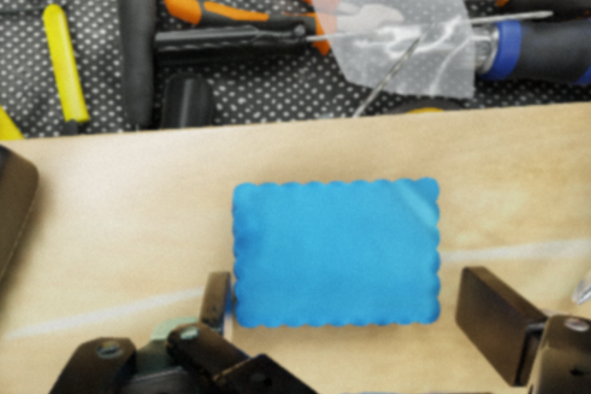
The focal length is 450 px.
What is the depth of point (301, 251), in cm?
13.8
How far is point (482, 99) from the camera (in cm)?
29.5
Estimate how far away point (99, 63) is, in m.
0.294
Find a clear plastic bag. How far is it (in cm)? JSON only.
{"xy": [363, 4], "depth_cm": 27.4}
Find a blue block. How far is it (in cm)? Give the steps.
Pixel: (387, 250)
Edge pixels: (234, 256), (436, 250)
Span in pixels = √((436 − 234)² + (256 − 250)²) = 202 px
True span ≈ 6.2 cm
Depth = focal length × true span ÷ span in pixels = 450 × 6.2 ÷ 202 = 13.8 cm
